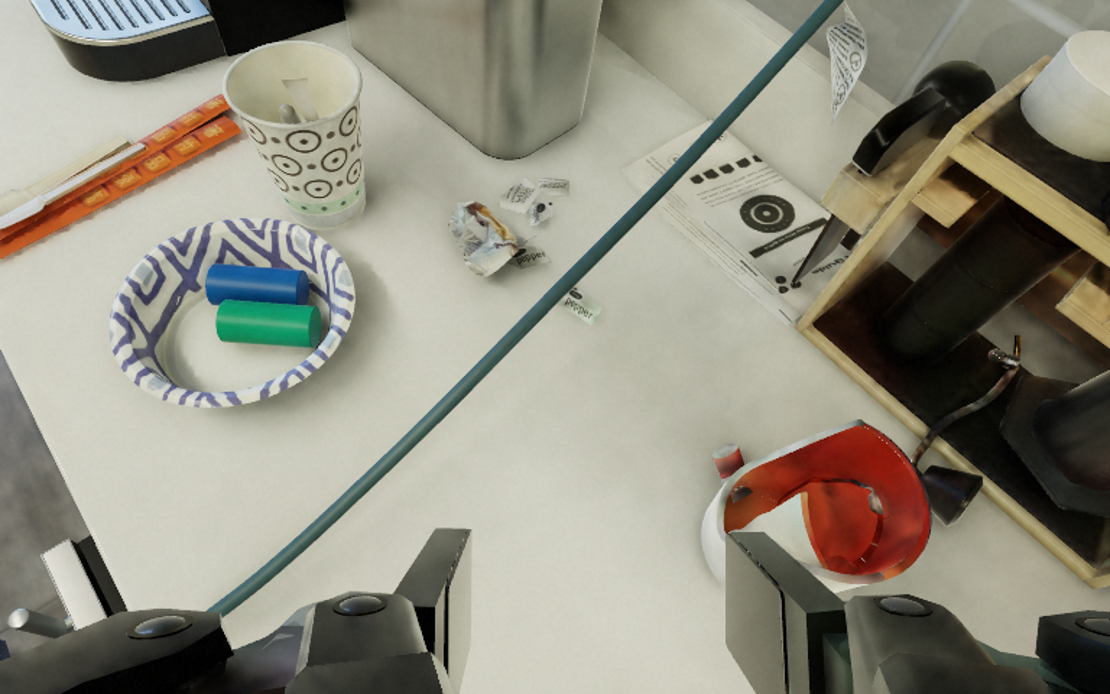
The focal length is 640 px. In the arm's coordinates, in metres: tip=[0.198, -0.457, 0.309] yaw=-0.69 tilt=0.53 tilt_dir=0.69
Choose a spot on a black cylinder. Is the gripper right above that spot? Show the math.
Black cylinder: at (996, 240)
Going straight down, the gripper lands at: (516, 685)
Offset right in the picture ≈ 0.274 m
Offset up in the picture ≈ 0.232 m
Picture right, in the arm's axes = (cos(yaw), sin(yaw)) = (cos(-0.69), sin(-0.69)) = (0.771, -0.637)
Picture up, in the arm's axes = (-sin(yaw), cos(yaw)) = (0.637, 0.771)
Move = offset right × picture right + offset up × picture up = 0.274 × (0.771, -0.637) + 0.232 × (0.637, 0.771) = (0.359, 0.004) m
New position = tip + move = (0.198, -0.457) + (0.359, 0.004) = (0.557, -0.453) m
Length of the move = √(0.359² + 0.004²) = 0.359 m
Lined up (within 0.02 m)? 0.359 ≥ 0.02, so no
